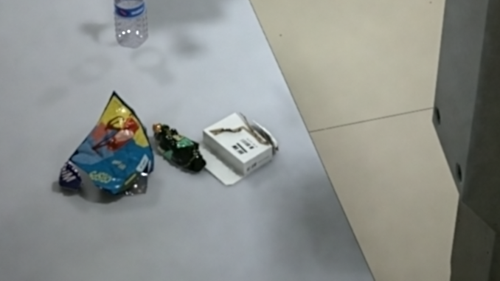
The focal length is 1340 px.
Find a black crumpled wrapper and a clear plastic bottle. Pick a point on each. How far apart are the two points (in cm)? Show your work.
Black crumpled wrapper: at (167, 137), depth ≈ 216.2 cm
Clear plastic bottle: at (127, 10), depth ≈ 233.2 cm
Difference in the image plane ≈ 22.0 cm
Depth difference = 233.2 - 216.2 = 17.0 cm
Distance = √(difference in the image plane² + depth difference²) = √(22.0² + 17.0²) = 27.8 cm
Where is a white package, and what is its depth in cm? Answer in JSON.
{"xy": [222, 152], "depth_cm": 216.5}
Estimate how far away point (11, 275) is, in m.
1.982
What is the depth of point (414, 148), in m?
3.279
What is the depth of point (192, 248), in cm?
202.8
